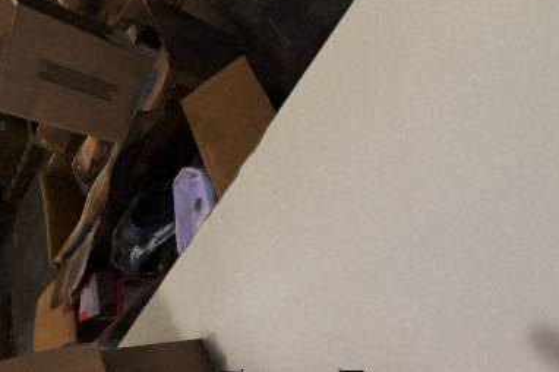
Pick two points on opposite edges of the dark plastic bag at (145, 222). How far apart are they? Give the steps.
True size ≈ 14.0 cm
Edge pixels: (128, 205), (163, 240)
Size in the image = √((163 − 128)² + (240 − 205)²) = 49 px
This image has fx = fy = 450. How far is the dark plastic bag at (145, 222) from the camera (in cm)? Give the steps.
Distance = focal length × true size / size in the image = 450 × 14.0 / 49 = 128.6 cm
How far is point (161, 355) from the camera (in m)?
0.51
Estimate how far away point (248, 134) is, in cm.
95.5
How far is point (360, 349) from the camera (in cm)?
39.2
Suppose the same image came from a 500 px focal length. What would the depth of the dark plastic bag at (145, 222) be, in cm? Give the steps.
Distance = focal length × true size / size in the image = 500 × 14.0 / 49 = 142.9 cm
